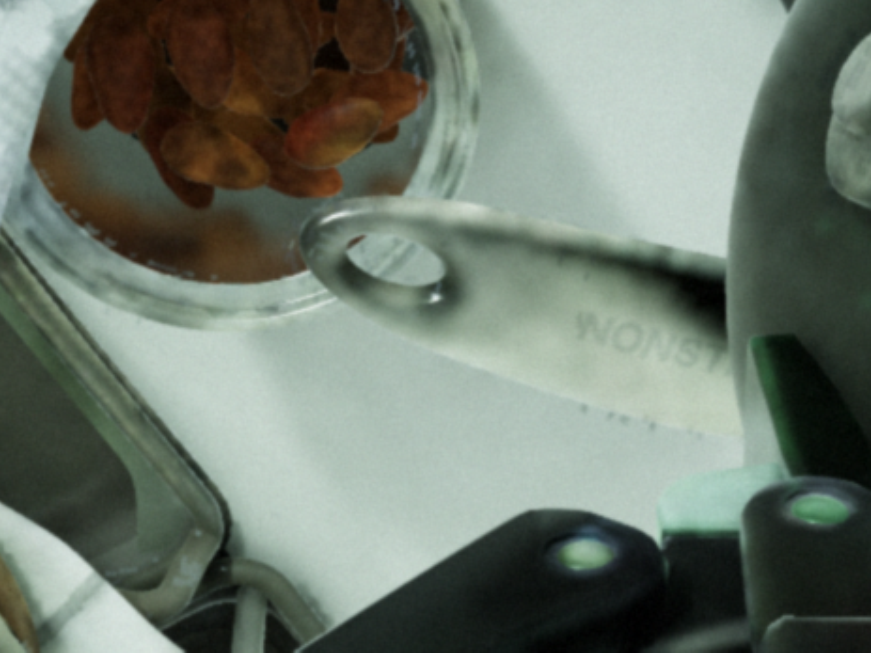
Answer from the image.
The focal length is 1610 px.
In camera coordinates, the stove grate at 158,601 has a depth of 34.9 centimetres.
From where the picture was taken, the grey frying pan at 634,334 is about 23.9 centimetres away.
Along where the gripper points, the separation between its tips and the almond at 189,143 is 14.2 centimetres.
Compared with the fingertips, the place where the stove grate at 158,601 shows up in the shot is lower.
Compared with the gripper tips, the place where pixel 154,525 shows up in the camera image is lower.
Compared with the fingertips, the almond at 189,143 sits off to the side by 9.1 centimetres to the left.
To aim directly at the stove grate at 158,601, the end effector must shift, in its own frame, down.
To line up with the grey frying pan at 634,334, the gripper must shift left.
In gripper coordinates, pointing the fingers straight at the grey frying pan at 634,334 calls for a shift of 1.2 centimetres to the left and 1.7 centimetres down.
